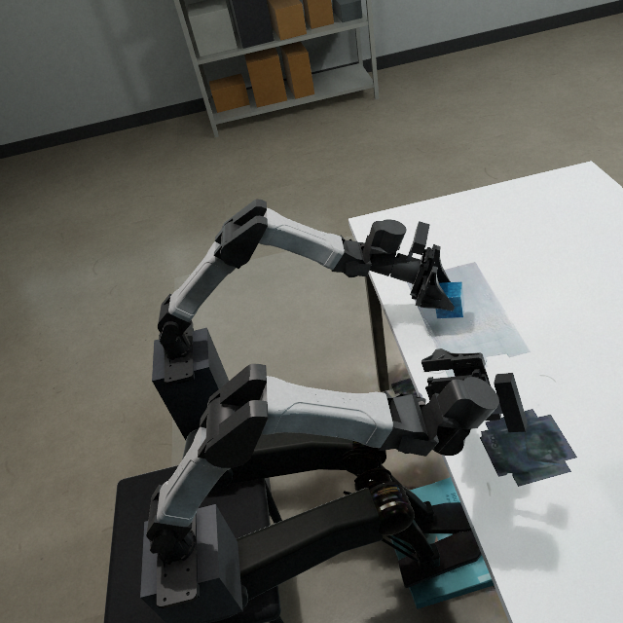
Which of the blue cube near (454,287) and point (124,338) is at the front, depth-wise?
The blue cube near (454,287)
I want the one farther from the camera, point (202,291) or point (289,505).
Point (289,505)
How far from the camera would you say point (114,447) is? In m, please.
2.15 metres
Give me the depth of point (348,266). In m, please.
1.19 metres
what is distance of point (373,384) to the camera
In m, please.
2.17 metres
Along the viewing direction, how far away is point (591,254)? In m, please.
1.39 metres
